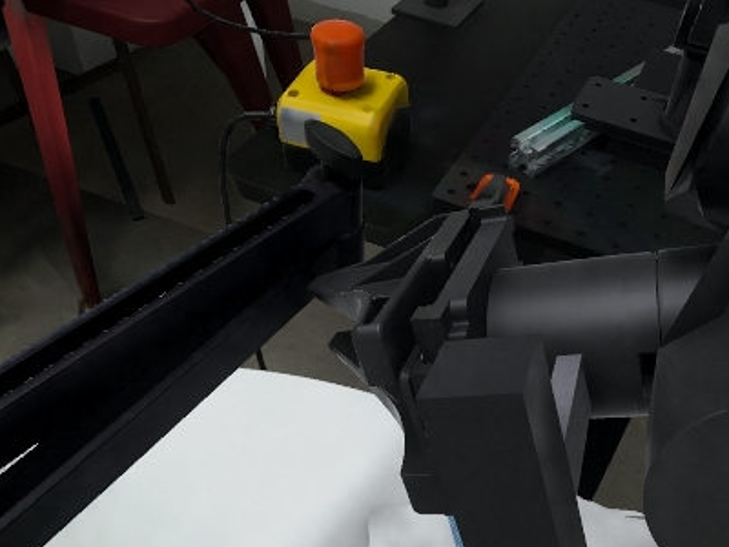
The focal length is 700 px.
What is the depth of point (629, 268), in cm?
22.9
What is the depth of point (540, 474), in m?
0.160
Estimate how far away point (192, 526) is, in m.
0.456
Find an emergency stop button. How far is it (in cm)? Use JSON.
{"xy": [336, 55], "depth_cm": 48.0}
